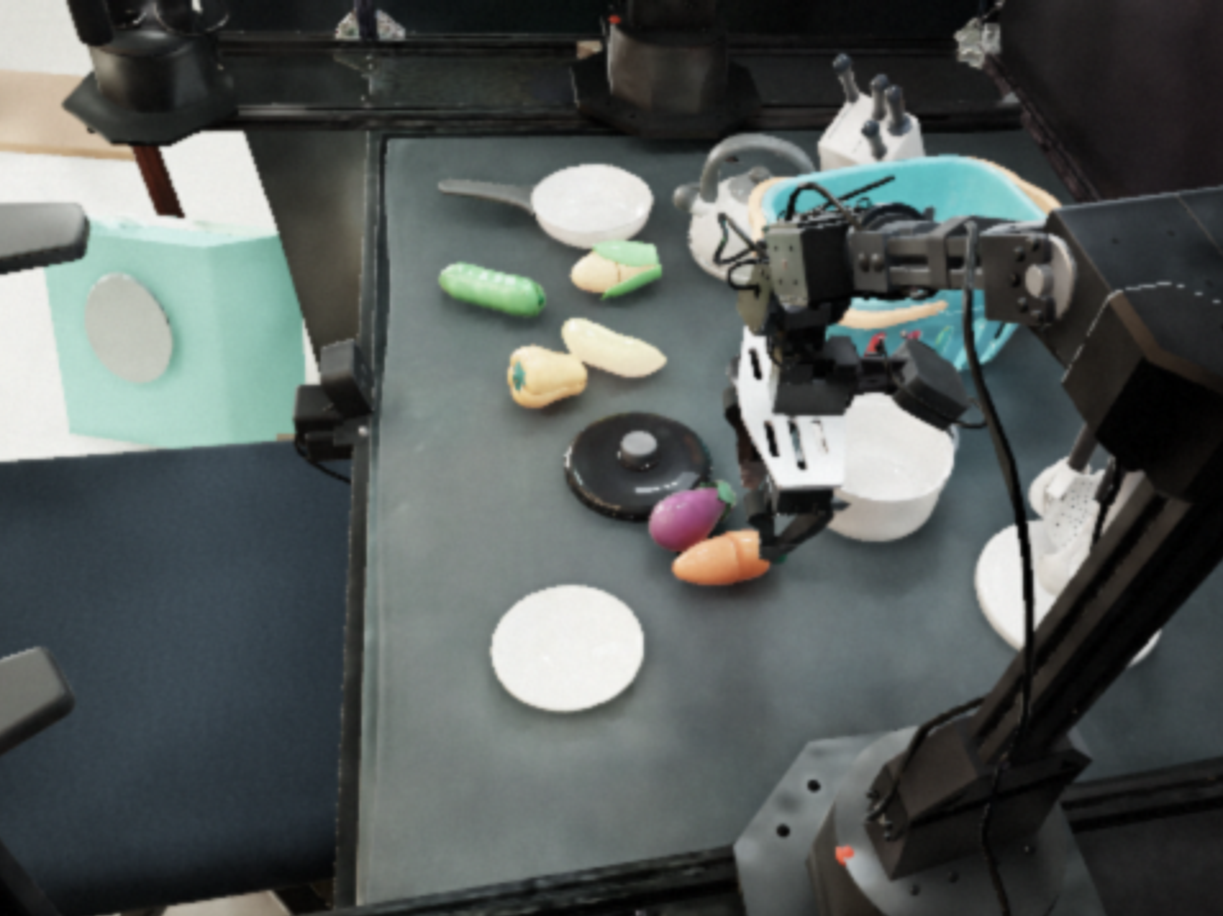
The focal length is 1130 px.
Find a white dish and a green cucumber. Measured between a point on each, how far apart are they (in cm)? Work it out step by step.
White dish: at (529, 653), depth ≈ 75.2 cm
Green cucumber: at (529, 304), depth ≈ 98.1 cm
Difference across the image ≈ 26.7 cm
Depth difference = 98.1 − 75.2 = 22.9 cm
Distance = √(difference across the image² + depth difference²) = √(26.7² + 22.9²) = 35.2 cm
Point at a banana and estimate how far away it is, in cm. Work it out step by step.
Position in the image: (629, 355)
Edges: (561, 332), (658, 368)
Size in pixels = √((658 − 561)² + (368 − 332)²) = 103 px
Physical size ≈ 8.9 cm
Distance from the camera = focal length × physical size / size in pixels = 1130 × 8.9 / 103 = 97.6 cm
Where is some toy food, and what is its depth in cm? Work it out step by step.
Position in the image: (532, 375)
Edges: (507, 377), (587, 377)
Size in pixels = 587 − 507 = 80 px
Physical size ≈ 6.3 cm
Distance from the camera = focal length × physical size / size in pixels = 1130 × 6.3 / 80 = 89.0 cm
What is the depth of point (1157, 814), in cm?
71.9
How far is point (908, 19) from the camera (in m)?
1.436
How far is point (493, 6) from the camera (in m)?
1.320
